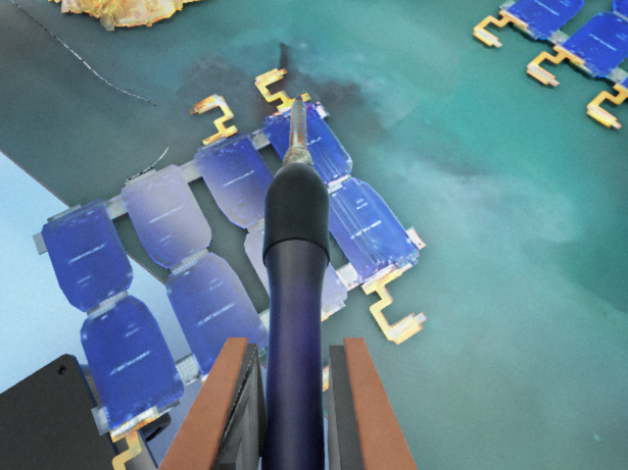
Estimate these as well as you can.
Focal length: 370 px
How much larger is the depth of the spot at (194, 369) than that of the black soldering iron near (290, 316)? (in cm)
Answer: 6.8 centimetres
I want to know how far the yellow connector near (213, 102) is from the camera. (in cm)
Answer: 22.2 centimetres
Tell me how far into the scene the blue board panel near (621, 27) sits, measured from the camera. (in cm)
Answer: 24.6 centimetres
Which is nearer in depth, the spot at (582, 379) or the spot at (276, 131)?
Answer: the spot at (582, 379)
